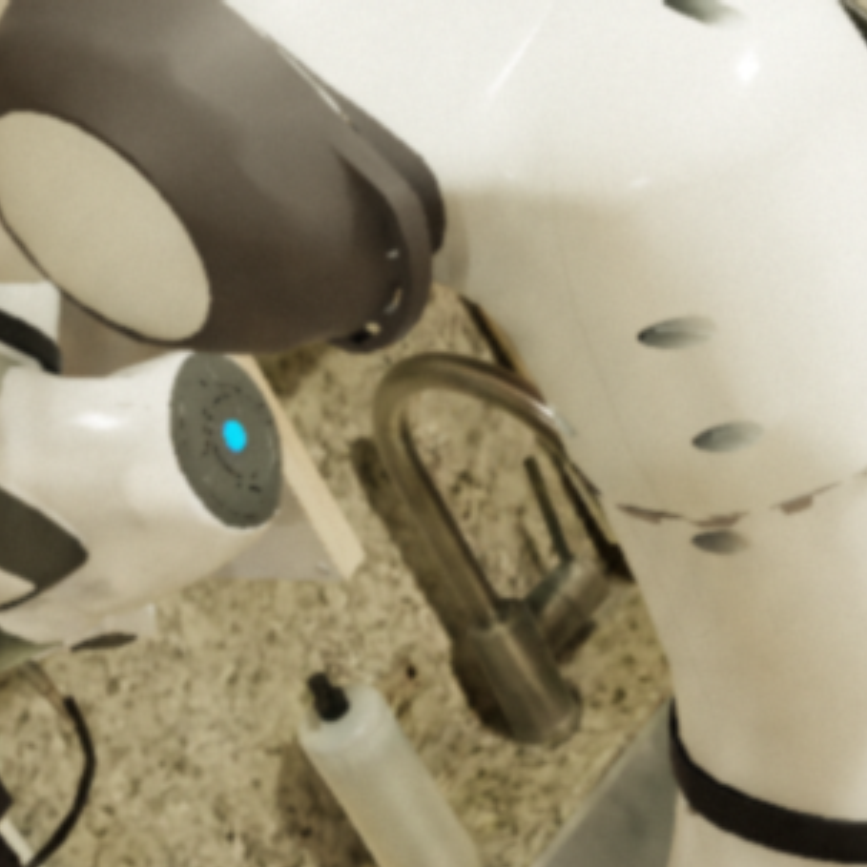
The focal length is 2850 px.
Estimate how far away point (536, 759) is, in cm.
206.2
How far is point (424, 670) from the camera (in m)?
2.075
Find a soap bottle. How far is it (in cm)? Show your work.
Position in the image: (367, 759)
Edges: (353, 823), (429, 775)
Span in pixels = √((429 − 353)² + (823 − 775)²) = 90 px
Physical span ≈ 6.1 cm
Distance from the camera = focal length × physical span / span in pixels = 2850 × 6.1 / 90 = 193.2 cm
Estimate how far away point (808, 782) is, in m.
0.734
